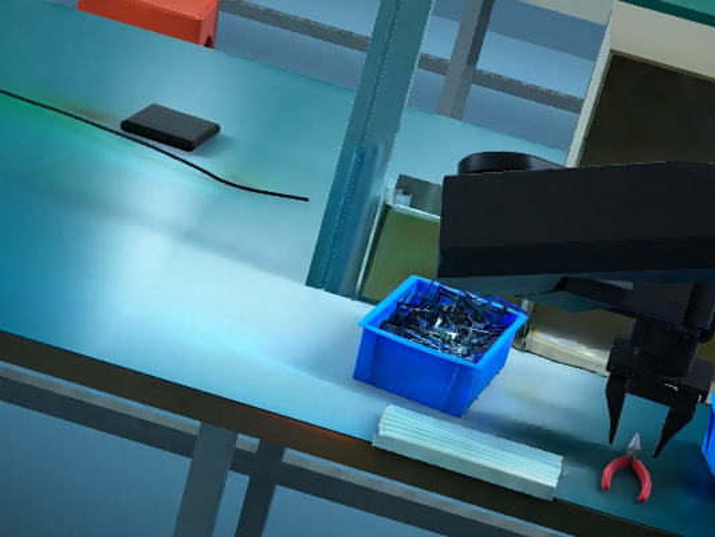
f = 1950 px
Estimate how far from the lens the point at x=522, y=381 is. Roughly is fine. 7 ft.
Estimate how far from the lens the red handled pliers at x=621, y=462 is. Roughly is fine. 6 ft.
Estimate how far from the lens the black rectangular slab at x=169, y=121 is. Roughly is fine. 9 ft.
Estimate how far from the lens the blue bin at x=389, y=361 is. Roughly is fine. 6 ft.
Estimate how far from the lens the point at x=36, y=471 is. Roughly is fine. 10 ft.
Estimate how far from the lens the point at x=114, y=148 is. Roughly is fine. 8 ft.
